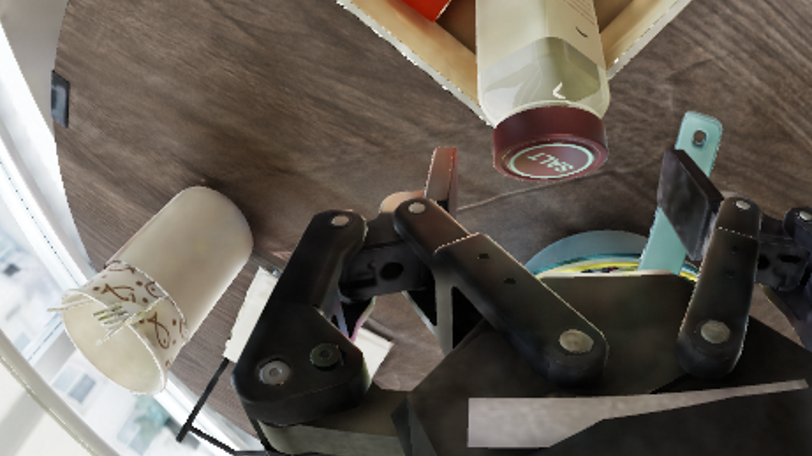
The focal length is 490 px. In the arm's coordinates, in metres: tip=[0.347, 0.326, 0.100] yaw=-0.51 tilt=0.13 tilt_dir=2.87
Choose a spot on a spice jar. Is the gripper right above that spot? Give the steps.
Spice jar: pixel (552, 27)
Going straight down, the gripper lands at: (557, 154)
Error right in the picture ≈ -0.004 m
Error up in the picture ≈ 0.042 m
Picture right, in the arm's axes = (cos(yaw), sin(yaw)) = (cos(-0.51), sin(-0.51)) = (0.873, -0.488)
Picture up, in the arm's axes = (-sin(yaw), cos(yaw)) = (0.488, 0.873)
Move = error right × picture right + error up × picture up = -0.004 × (0.873, -0.488) + 0.042 × (0.488, 0.873) = (0.017, 0.039) m
Target = tip + move = (0.347, 0.326) + (0.017, 0.039) = (0.364, 0.365) m
Distance to move = √(0.017² + 0.039²) = 0.043 m
Lined up (within 0.02 m)? 0.043 ≥ 0.02, so no
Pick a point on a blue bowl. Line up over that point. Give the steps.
Blue bowl: pixel (589, 247)
Going straight down, the gripper lands at: (557, 154)
Error right in the picture ≈ 0.026 m
Error up in the picture ≈ -0.083 m
Picture right, in the arm's axes = (cos(yaw), sin(yaw)) = (cos(-0.51), sin(-0.51)) = (0.873, -0.488)
Picture up, in the arm's axes = (-sin(yaw), cos(yaw)) = (0.488, 0.873)
Move = error right × picture right + error up × picture up = 0.026 × (0.873, -0.488) + (-0.083) × (0.488, 0.873) = (-0.018, -0.085) m
Target = tip + move = (0.347, 0.326) + (-0.018, -0.085) = (0.329, 0.241) m
Distance to move = √((-0.018)² + (-0.085)²) = 0.087 m
Lined up already (within 0.02 m)? 0.087 ≥ 0.02, so no
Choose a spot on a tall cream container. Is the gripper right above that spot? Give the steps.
Tall cream container: pixel (199, 226)
Going straight down, the gripper lands at: (557, 154)
Error right in the picture ≈ -0.231 m
Error up in the picture ≈ -0.102 m
Picture right, in the arm's axes = (cos(yaw), sin(yaw)) = (cos(-0.51), sin(-0.51)) = (0.873, -0.488)
Picture up, in the arm's axes = (-sin(yaw), cos(yaw)) = (0.488, 0.873)
Move = error right × picture right + error up × picture up = -0.231 × (0.873, -0.488) + (-0.102) × (0.488, 0.873) = (-0.251, 0.024) m
Target = tip + move = (0.347, 0.326) + (-0.251, 0.024) = (0.096, 0.350) m
Distance to move = √((-0.251)² + 0.024²) = 0.252 m
Lined up (within 0.02 m)? 0.252 ≥ 0.02, so no
